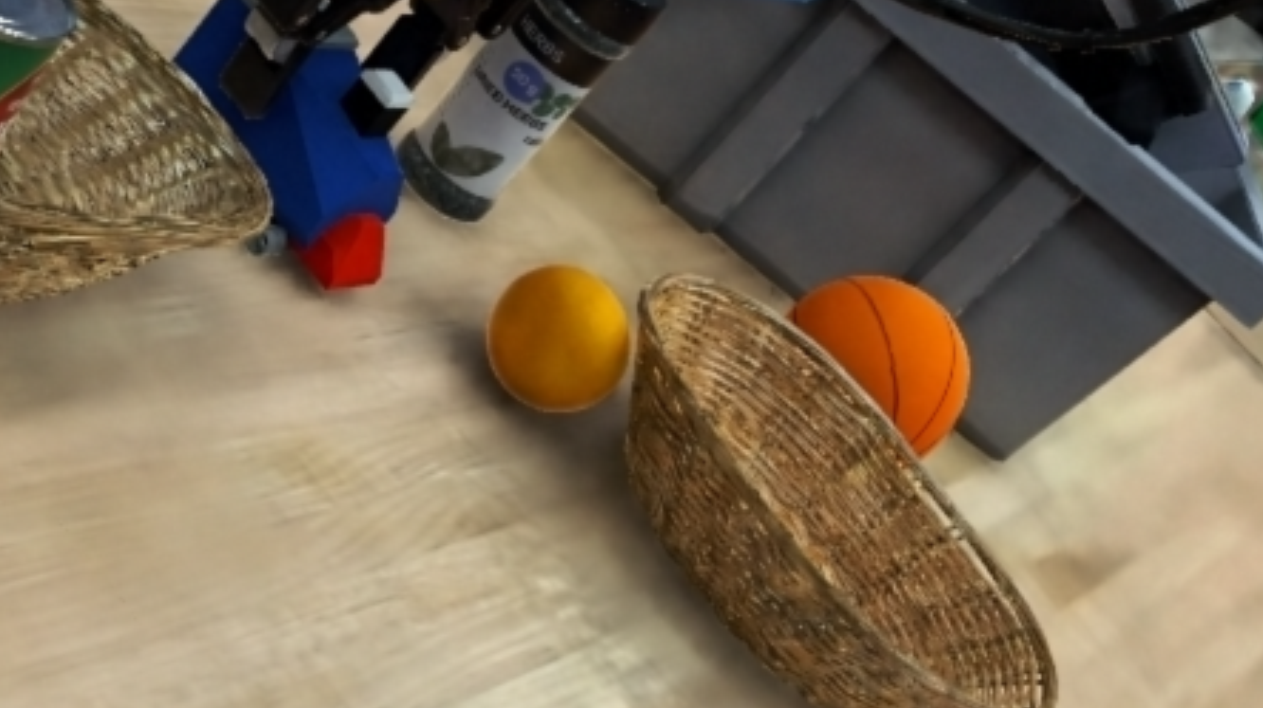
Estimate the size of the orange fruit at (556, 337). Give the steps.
Physical size ≈ 5.6 cm
Opposite edges: (506, 287), (611, 392)
Size in the image = √((611 - 506)² + (392 - 287)²) = 148 px
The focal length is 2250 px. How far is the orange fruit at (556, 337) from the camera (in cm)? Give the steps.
Distance from the camera = focal length · physical size / size in the image = 2250 · 5.6 / 148 = 85.1 cm
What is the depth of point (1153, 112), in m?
1.077
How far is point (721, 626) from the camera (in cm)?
84.7
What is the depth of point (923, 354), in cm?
96.2
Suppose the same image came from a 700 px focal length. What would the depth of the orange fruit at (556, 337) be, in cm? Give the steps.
Distance from the camera = focal length · physical size / size in the image = 700 · 5.6 / 148 = 26.5 cm
